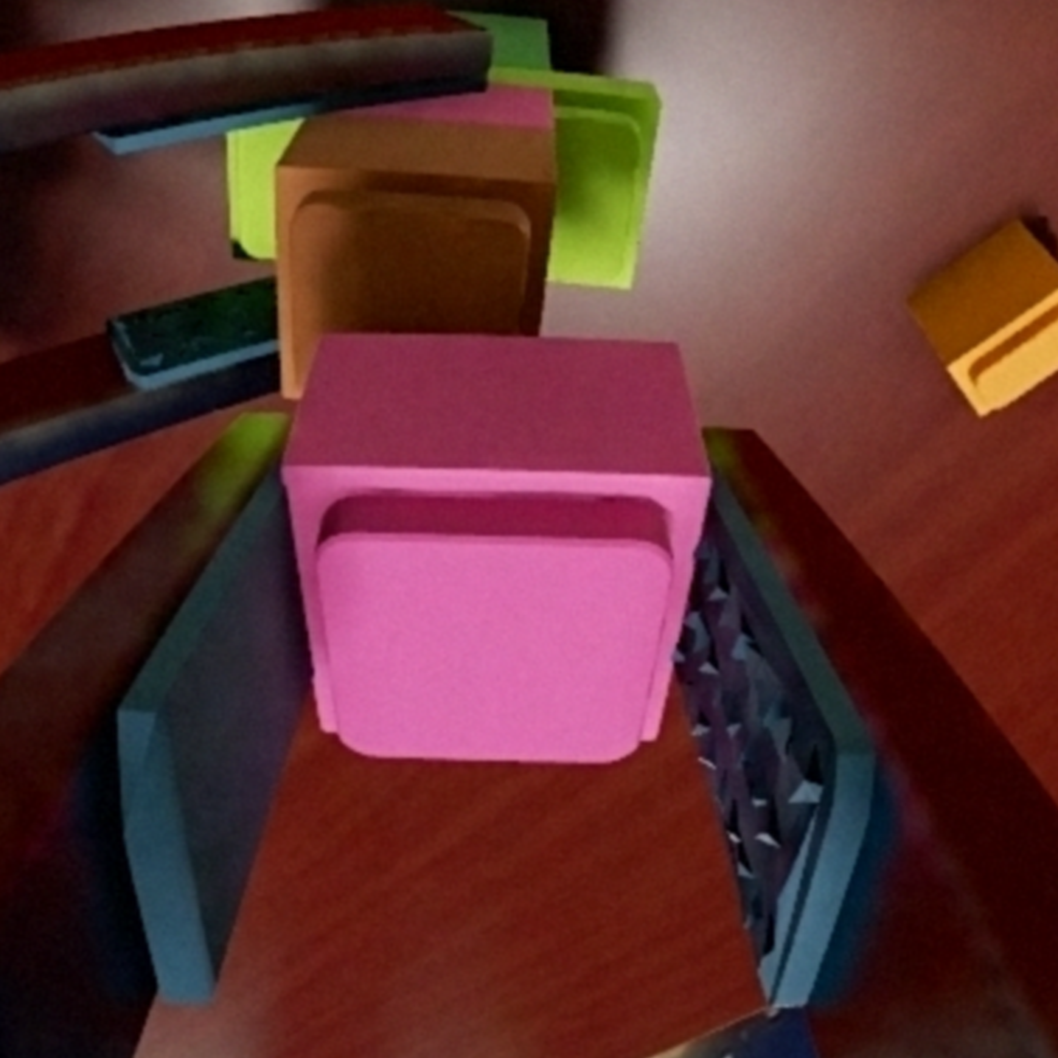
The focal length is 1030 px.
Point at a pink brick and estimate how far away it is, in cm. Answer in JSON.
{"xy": [534, 512], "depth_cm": 7.4}
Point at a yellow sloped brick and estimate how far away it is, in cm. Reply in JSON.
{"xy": [992, 315], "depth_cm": 18.3}
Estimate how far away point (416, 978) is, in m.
0.433
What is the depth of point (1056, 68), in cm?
16.9
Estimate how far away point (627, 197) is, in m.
0.142
